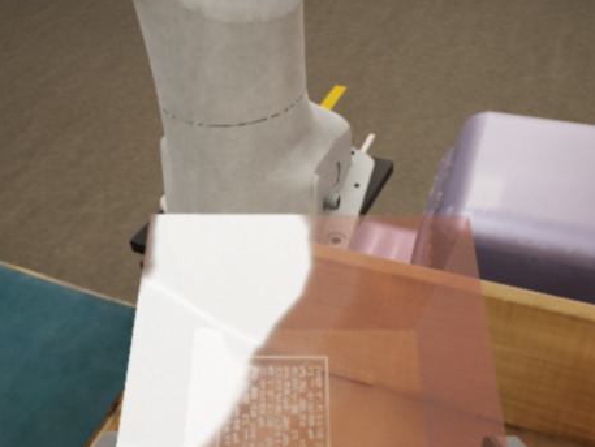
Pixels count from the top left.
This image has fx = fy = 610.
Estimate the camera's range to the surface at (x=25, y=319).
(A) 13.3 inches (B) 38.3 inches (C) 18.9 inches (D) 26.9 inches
C
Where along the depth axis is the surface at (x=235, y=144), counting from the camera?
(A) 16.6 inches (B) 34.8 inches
A
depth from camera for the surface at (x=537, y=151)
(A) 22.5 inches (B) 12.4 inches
A
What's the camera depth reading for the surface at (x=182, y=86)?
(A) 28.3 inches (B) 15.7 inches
B
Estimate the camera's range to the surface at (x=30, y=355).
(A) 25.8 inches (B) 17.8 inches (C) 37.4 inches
B
